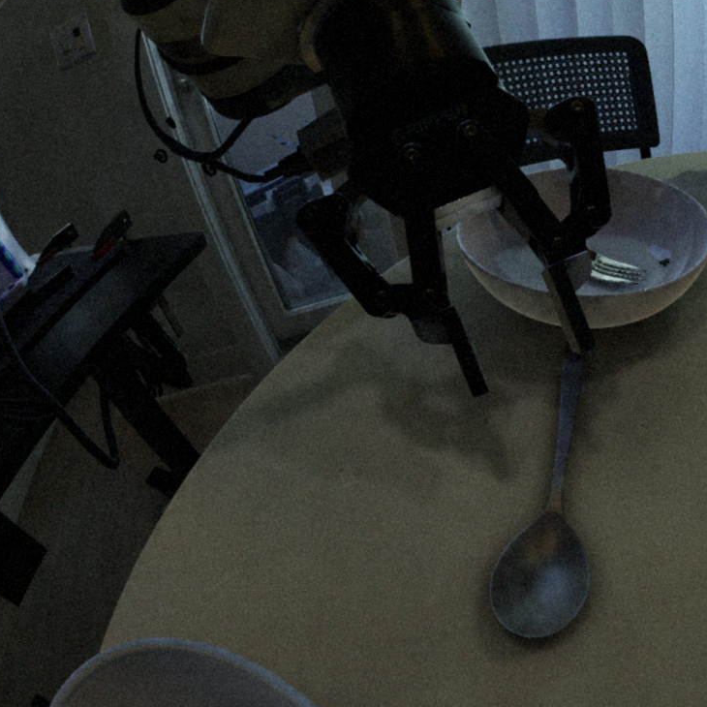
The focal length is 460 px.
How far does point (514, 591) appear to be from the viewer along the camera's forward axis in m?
0.166

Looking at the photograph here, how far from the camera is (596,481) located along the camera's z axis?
0.196 m

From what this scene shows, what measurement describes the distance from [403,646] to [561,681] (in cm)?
6.6

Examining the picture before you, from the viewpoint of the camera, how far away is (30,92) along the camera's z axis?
0.927 meters

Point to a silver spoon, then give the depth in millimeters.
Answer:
(537, 568), 175 millimeters

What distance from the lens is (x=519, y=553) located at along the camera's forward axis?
182 mm

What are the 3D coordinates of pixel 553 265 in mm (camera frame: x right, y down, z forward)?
(77, -34, 165)

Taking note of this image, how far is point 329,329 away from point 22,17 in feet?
4.282

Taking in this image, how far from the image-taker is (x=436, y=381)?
10.92 inches

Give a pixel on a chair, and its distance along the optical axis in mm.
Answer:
[508, 53], 709 mm

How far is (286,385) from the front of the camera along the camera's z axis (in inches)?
12.35

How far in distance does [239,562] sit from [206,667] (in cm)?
13.8

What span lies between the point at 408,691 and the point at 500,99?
0.824ft

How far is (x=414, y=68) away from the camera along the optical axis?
0.499 feet

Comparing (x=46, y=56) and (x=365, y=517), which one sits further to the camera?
(x=46, y=56)

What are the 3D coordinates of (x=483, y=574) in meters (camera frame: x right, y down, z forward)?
(0.053, 0.100, 0.184)

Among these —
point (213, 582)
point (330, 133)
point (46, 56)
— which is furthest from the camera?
point (46, 56)

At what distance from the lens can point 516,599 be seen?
0.162 m

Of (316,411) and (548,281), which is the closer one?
(548,281)
